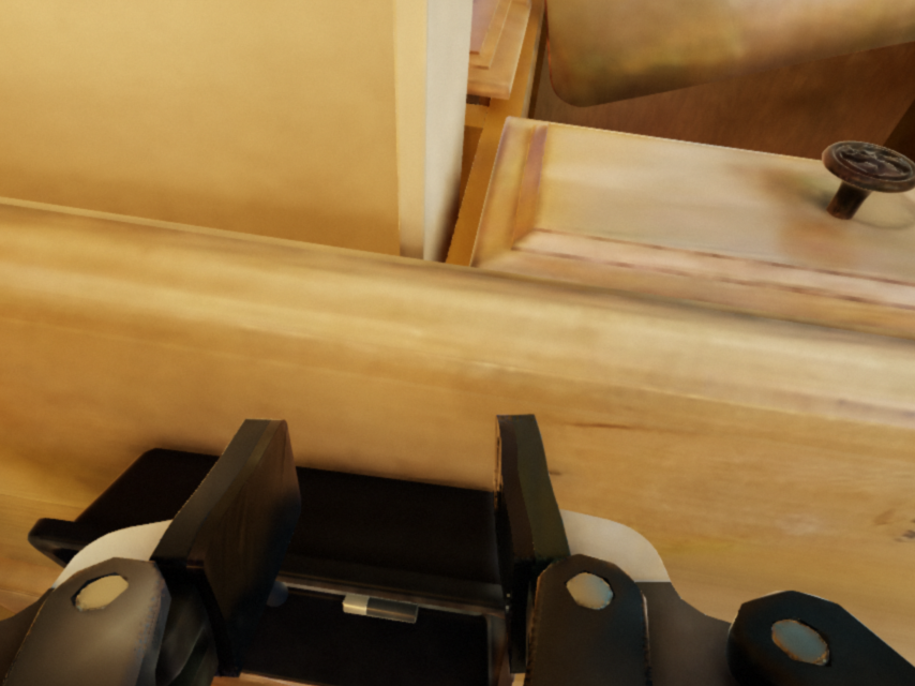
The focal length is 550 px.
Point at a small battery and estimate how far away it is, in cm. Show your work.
Position in the image: (384, 608)
Edges: (342, 602), (417, 613)
Size in the image = √((417 − 342)² + (613 − 602)²) = 76 px
Actual size ≈ 4.4 cm
Depth = focal length × actual size / size in the image = 550 × 4.4 / 76 = 31.8 cm
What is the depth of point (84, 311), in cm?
16.6
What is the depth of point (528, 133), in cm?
23.7
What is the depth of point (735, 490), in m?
0.185
